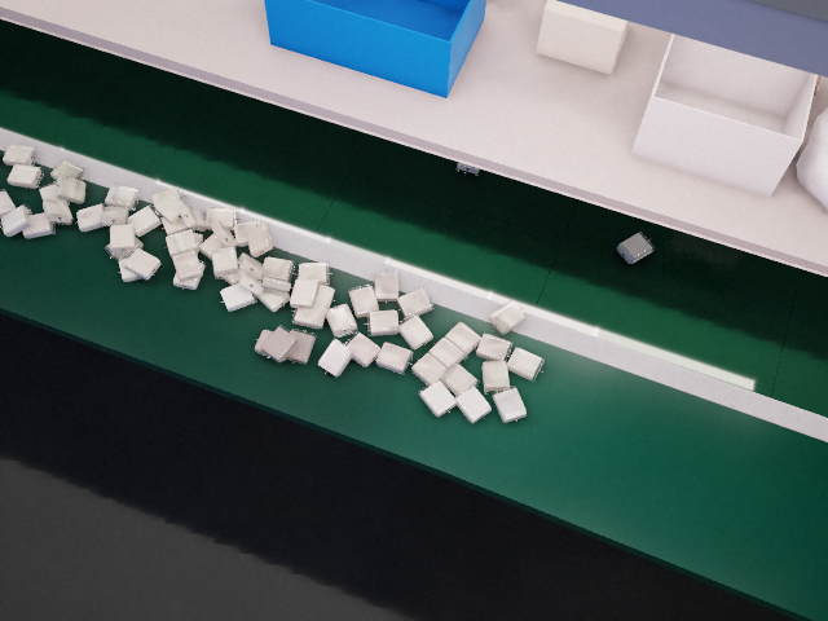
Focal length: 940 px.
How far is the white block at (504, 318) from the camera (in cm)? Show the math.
True size ≈ 5.9 cm
Edges: (493, 327), (521, 307)
Size in the image = √((521 − 493)² + (327 − 307)²) = 34 px
Distance from the camera = focal length × true size / size in the image = 940 × 5.9 / 34 = 163.1 cm
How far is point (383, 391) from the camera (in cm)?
153.7
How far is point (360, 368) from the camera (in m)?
1.557
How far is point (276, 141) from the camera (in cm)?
178.2
